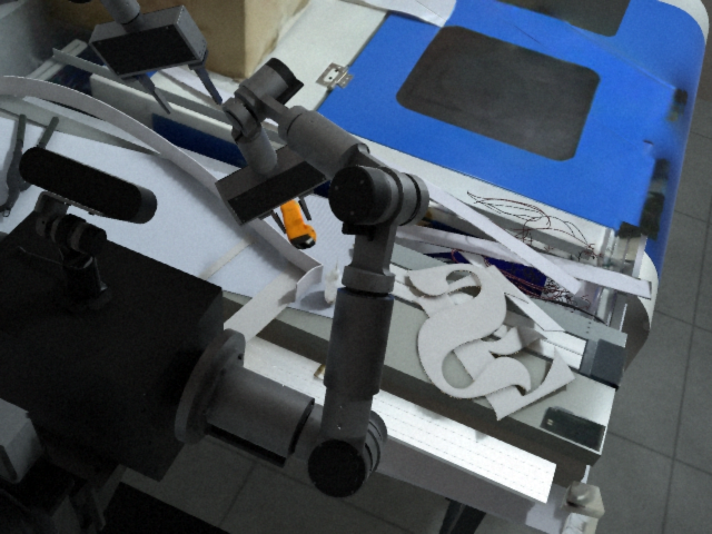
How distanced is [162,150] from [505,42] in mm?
1101

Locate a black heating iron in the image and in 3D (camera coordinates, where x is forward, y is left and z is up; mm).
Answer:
(12, 176), at (1552, 692, 183)

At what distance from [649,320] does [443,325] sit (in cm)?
56.8

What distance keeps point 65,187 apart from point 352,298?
13.44 inches

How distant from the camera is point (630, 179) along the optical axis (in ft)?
6.27

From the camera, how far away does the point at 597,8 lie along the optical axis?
2434 millimetres

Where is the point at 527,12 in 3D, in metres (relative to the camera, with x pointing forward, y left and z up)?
(2.366, -0.528, 0.781)

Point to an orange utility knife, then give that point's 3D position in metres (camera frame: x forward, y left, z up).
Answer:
[296,233], at (1.282, 0.099, 0.056)

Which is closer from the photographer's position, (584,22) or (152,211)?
(152,211)

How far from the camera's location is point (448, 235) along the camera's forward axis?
1.71 metres

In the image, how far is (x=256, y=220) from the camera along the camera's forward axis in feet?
5.08

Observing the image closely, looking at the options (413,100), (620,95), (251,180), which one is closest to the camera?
(251,180)

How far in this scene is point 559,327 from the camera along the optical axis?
56.90 inches

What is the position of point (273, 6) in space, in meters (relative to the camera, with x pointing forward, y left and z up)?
(1.971, 0.212, 0.668)

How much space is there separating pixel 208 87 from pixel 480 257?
2.324ft

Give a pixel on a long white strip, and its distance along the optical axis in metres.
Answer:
(513, 244), 1.614 metres

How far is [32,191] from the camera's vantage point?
5.148 ft

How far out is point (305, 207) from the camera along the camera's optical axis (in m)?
1.27

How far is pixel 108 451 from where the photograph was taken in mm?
1044

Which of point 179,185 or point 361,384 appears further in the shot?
point 179,185
